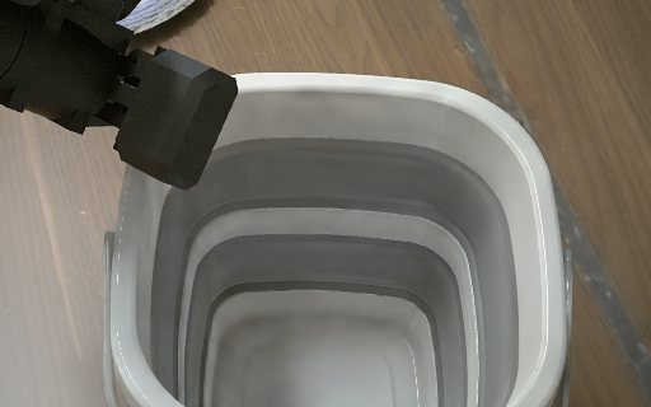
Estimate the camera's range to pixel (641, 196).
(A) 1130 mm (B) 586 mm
A
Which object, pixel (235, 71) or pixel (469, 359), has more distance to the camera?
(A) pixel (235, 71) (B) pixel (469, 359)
A
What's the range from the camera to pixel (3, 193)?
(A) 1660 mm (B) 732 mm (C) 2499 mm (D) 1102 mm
D
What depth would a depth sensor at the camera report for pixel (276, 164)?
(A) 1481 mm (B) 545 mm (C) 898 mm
C
